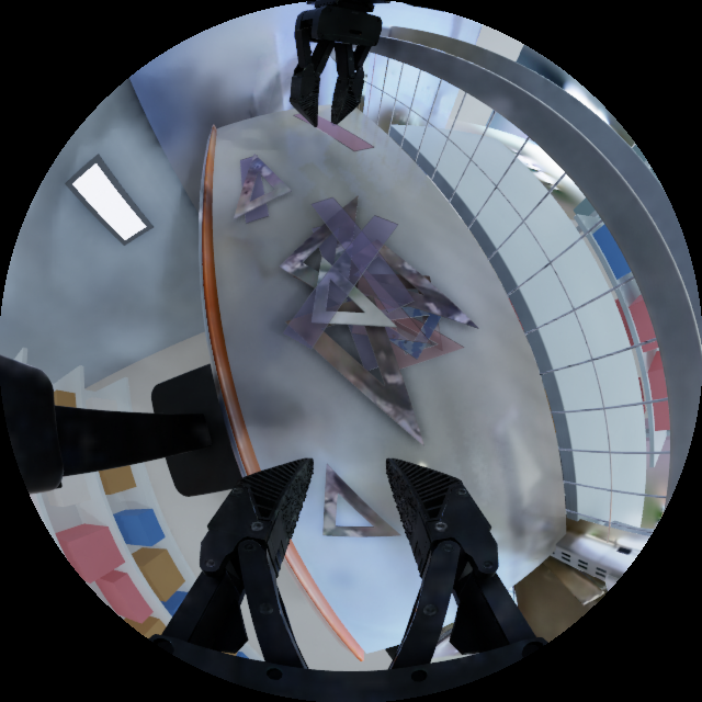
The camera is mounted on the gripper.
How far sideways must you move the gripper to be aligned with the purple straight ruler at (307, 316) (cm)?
Estimate: 3.4cm to the left.

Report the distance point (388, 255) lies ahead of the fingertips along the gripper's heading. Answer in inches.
Roughly 3.7in ahead of the tips.

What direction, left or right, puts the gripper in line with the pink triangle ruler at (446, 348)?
It's right for the pink triangle ruler at (446, 348).

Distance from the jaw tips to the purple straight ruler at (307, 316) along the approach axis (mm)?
About 57mm.

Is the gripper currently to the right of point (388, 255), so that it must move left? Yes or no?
No.

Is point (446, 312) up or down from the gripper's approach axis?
Go up.

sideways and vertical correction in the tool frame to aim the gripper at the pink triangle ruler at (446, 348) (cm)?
It's 8.8cm to the right and 6.9cm up.

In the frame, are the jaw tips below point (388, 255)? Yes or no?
Yes.

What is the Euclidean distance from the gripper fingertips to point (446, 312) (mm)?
The gap is 155mm.

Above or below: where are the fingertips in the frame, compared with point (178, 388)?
The fingertips appear below point (178, 388) in the frame.

